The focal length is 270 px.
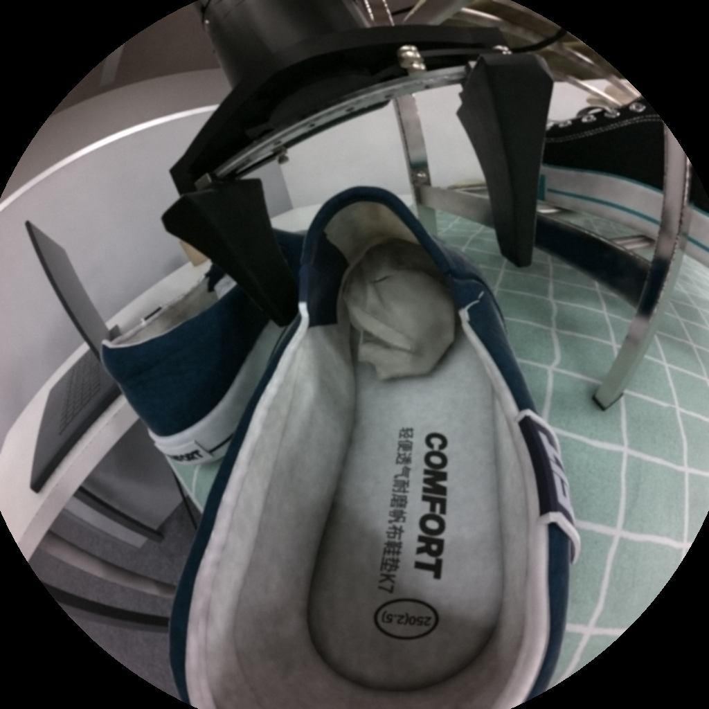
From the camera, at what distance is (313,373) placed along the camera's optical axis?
8.5 centimetres

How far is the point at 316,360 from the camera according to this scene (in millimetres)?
90

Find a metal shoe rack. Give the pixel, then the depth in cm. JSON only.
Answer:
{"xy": [616, 266], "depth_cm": 6.4}

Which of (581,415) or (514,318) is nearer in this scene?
(581,415)

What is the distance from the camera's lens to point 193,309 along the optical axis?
16.6cm

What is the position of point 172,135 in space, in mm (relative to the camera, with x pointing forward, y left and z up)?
(516, 597, 719)

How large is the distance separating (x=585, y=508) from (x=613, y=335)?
0.405ft

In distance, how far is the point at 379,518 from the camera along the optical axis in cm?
6.8

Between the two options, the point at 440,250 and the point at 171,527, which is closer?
the point at 440,250

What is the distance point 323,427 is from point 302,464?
0.048 feet

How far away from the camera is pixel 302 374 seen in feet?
0.26

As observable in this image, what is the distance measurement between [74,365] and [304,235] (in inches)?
21.85

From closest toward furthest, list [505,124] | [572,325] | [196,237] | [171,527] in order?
[505,124]
[196,237]
[572,325]
[171,527]

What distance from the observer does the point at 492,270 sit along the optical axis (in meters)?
0.21

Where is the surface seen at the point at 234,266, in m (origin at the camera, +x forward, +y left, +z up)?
(0.093, 0.047, 0.034)

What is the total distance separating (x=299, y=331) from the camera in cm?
7.6

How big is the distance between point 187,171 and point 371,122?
83.5 centimetres

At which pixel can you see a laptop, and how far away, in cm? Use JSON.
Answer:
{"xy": [91, 391], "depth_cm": 22.3}

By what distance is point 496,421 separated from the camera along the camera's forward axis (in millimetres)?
79
